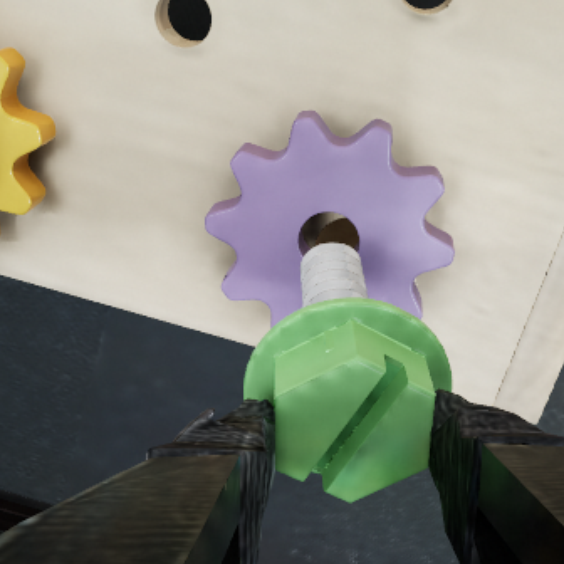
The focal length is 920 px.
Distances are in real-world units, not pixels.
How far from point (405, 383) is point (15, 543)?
0.216ft

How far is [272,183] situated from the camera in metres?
0.19

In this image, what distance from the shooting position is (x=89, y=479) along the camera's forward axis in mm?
394

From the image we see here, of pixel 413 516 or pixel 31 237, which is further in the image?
pixel 413 516

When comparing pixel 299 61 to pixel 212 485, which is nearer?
pixel 212 485

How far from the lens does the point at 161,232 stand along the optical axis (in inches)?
8.28

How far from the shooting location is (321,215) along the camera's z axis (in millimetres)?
204

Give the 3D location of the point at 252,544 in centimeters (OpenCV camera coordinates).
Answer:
(-0.4, 3.7, 12.7)

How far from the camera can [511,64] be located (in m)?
0.19

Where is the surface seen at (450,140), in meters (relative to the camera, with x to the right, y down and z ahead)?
(0.036, -0.030, 0.195)

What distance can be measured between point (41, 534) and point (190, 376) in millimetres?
282

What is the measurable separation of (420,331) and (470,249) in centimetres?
6.6

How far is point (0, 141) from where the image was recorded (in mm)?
197

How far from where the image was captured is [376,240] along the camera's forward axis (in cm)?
19.6

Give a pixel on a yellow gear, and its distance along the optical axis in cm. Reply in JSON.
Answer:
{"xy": [7, 143], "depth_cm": 19.7}

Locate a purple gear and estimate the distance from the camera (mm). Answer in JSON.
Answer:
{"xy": [279, 182], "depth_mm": 194}

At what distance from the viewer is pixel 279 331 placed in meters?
0.14

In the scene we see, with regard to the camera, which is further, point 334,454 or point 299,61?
point 299,61

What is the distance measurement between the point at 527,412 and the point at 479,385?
0.01 metres
